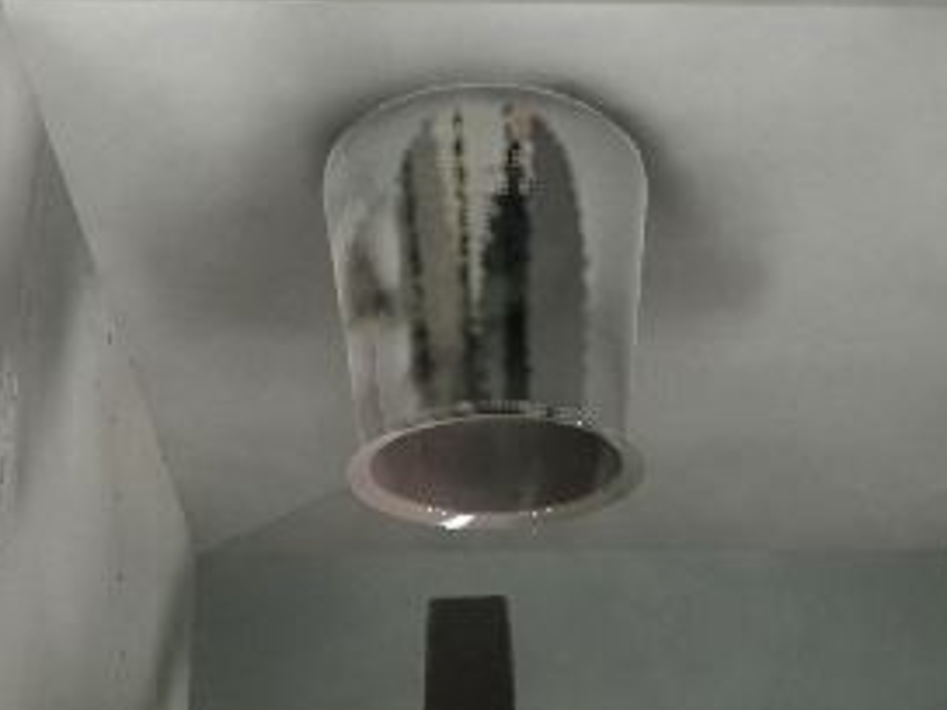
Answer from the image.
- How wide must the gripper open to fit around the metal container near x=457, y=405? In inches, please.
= 2.1
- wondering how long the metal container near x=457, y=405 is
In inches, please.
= 3.4
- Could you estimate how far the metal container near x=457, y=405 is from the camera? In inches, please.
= 12.6
